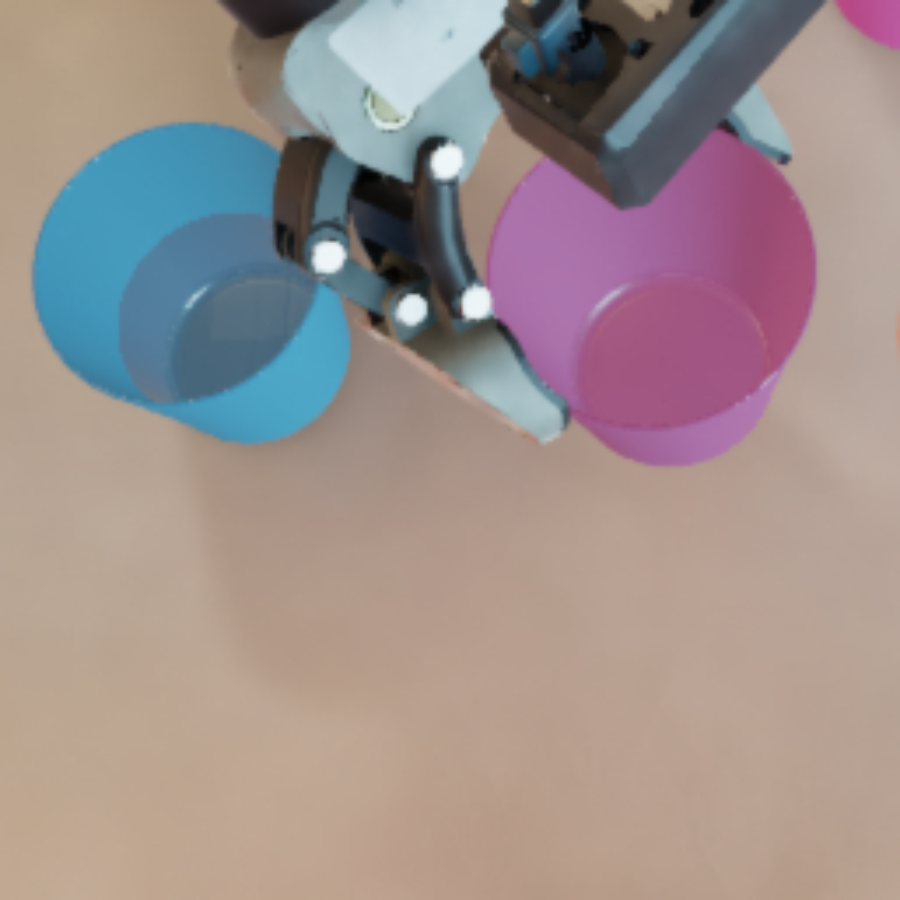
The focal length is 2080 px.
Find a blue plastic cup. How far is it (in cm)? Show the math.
Pixel: (127, 236)
Edge pixels: (118, 140), (245, 444)
Apparent size = √((245 − 118)² + (444 − 140)²) = 329 px
Physical size ≈ 9.4 cm
Depth = focal length × physical size ÷ apparent size = 2080 × 9.4 ÷ 329 = 59.4 cm
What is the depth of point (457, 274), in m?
0.46
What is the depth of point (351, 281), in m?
0.47
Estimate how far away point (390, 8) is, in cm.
44.2
